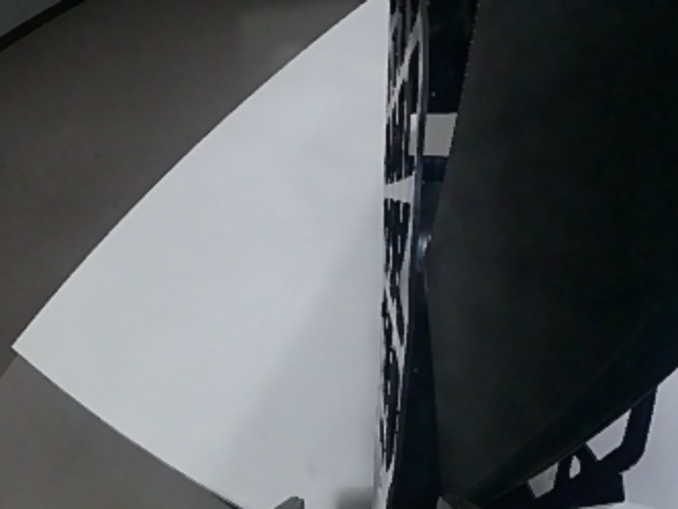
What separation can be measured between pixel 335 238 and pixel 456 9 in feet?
0.530

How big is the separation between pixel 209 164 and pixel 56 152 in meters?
1.698

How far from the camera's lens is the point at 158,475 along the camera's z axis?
902 millimetres

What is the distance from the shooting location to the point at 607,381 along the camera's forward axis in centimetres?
7.7

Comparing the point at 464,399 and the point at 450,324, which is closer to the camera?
the point at 464,399

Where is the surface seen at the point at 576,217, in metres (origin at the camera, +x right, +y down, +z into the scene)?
(0.050, -0.007, 0.091)

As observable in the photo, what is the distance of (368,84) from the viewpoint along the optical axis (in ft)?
1.425

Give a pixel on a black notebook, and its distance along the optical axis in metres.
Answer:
[636, 244], 0.069 metres

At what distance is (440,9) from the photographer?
23.7 centimetres

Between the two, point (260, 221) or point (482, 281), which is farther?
point (260, 221)

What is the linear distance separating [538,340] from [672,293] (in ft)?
0.174

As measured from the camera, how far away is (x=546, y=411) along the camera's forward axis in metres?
0.102

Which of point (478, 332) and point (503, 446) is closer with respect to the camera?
point (503, 446)

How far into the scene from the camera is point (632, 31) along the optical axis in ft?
0.213

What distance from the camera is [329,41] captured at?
1.641 ft

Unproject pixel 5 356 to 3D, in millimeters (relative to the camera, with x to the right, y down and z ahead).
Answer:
(-930, 293, 1075)

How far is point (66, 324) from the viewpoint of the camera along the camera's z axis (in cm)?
26.9

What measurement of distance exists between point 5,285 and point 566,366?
1.585 m
